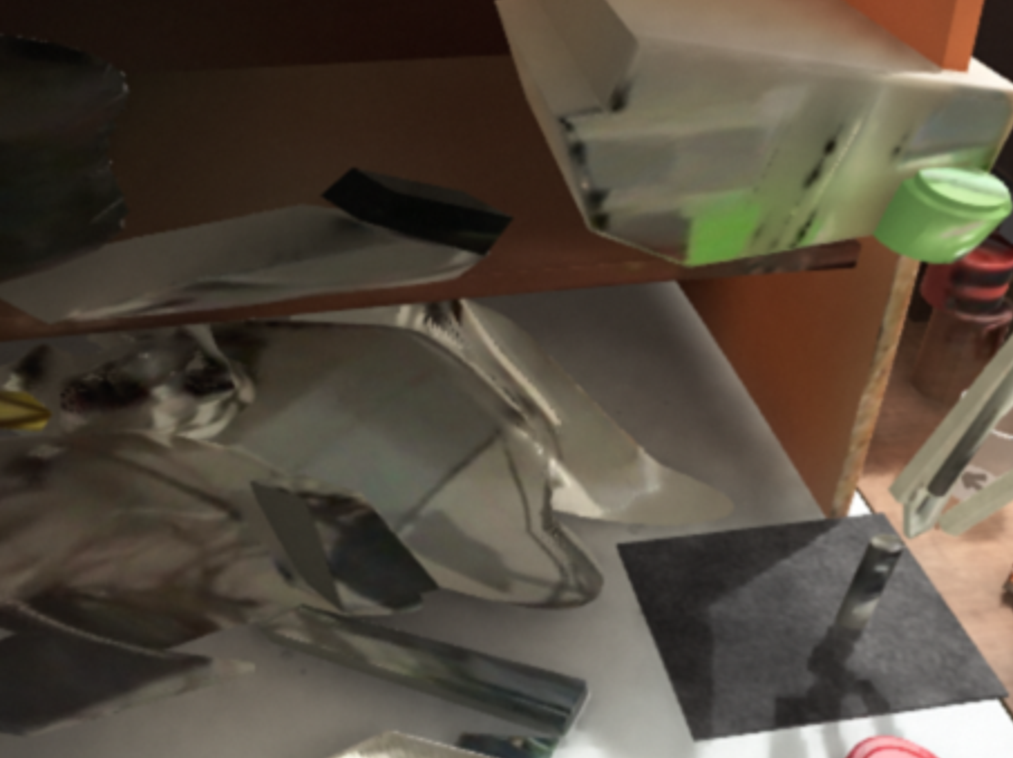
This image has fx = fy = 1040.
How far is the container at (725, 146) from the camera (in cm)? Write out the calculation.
Real span ~ 26.3 cm
Edges: (521, 82), (992, 166)
Apparent span = sqrt((992 - 521)**2 + (166 - 82)**2) = 478 px
Distance = focal length * real span / apparent span = 1040 * 26.3 / 478 = 57.2 cm
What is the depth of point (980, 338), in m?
0.820
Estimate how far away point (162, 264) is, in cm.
55.0
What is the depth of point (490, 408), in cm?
74.9
